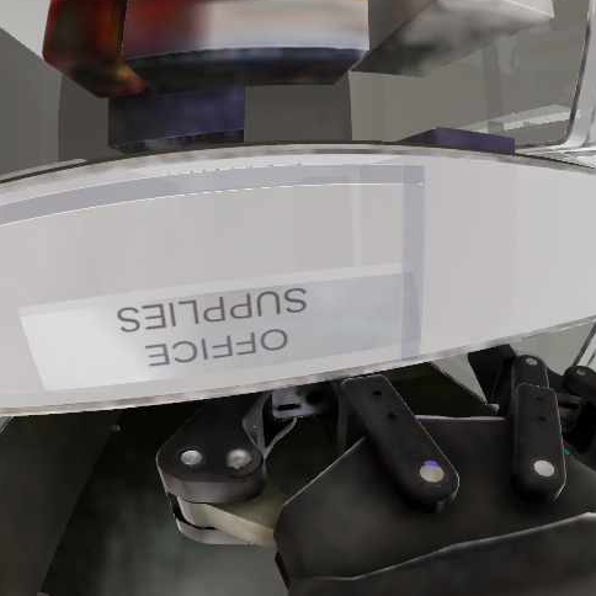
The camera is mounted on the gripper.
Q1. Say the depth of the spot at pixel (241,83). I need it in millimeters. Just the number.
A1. 121

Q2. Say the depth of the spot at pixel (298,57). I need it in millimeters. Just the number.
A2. 95

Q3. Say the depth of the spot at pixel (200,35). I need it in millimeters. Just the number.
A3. 82

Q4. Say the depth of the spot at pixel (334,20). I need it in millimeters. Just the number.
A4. 86

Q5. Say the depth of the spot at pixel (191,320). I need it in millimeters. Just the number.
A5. 73

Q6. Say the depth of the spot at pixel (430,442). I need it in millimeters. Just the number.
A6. 73

